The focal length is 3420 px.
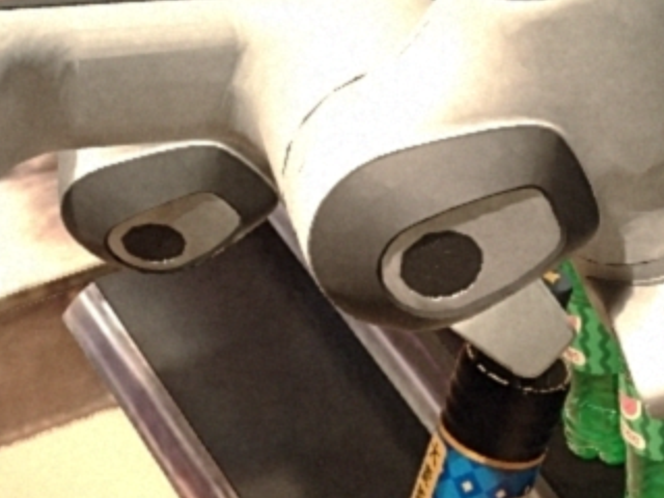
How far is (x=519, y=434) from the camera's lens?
1.85 metres

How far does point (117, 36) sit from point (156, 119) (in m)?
0.04

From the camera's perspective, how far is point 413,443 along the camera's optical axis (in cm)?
294.2

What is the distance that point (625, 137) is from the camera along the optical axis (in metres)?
1.29

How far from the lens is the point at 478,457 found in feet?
6.09

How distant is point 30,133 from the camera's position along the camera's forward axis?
1351 millimetres

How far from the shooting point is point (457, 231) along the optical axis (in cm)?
128.4

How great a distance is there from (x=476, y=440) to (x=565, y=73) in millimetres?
606

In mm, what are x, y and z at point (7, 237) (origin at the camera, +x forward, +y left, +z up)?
(3232, 306, 11)

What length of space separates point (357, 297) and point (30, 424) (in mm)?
2005

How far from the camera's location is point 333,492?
2900 millimetres

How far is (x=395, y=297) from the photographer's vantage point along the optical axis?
130.0cm

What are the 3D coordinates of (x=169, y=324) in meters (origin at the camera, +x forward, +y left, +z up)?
(3.100, 0.147, -0.069)

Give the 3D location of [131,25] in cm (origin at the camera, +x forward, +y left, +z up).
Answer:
(135.6, 7.9, 8.8)

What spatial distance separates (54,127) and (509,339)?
0.42 m

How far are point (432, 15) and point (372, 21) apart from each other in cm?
5.8

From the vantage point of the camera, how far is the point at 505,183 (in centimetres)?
127.6

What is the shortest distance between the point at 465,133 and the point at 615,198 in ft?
0.23
